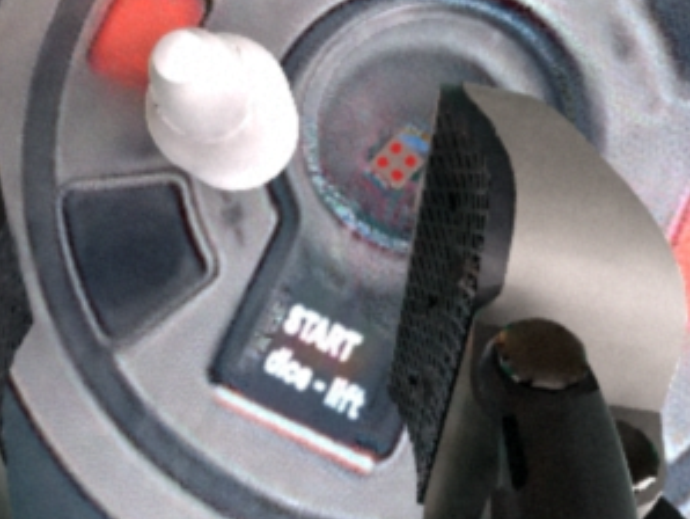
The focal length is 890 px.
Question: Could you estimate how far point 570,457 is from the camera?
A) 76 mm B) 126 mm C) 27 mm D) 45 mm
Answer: A)

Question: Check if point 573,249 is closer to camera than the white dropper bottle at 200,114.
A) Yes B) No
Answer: A)

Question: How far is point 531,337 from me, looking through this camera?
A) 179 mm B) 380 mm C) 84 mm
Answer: C)

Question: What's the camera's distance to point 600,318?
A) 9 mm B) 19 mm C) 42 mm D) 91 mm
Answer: D)

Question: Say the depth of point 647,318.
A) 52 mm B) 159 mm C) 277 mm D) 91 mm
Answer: D)

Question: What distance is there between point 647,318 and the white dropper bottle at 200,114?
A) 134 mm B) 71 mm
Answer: B)

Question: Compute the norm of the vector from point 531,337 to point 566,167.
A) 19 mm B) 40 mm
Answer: A)

